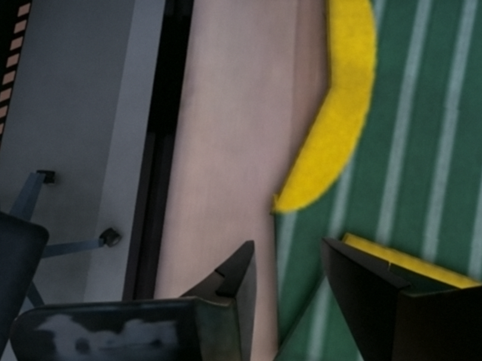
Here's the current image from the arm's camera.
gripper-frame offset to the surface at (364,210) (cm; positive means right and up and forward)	(4.6, 1.1, 2.7)
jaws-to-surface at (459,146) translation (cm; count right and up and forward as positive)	(10.0, 4.6, 3.8)
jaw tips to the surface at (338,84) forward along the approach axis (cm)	5.0
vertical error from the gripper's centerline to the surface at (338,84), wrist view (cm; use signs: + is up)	8.1
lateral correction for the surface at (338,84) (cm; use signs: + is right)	3.3
